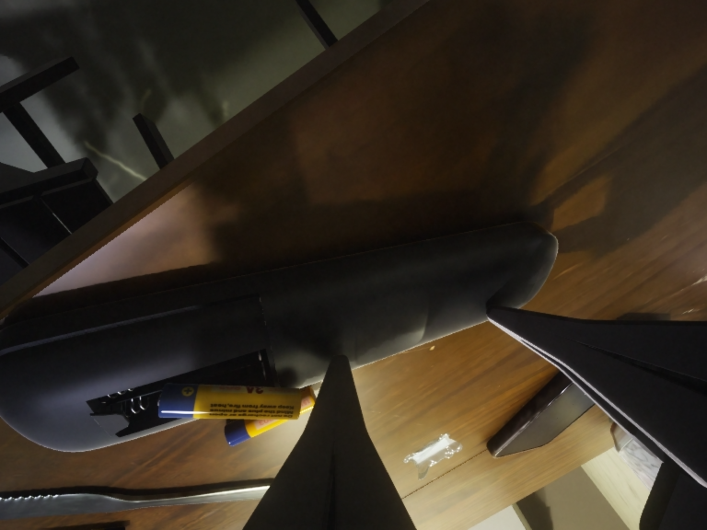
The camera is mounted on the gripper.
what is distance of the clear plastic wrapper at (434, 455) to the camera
approx. 0.302 m
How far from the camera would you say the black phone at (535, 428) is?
approx. 0.316 m
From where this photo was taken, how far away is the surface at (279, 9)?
approx. 0.709 m
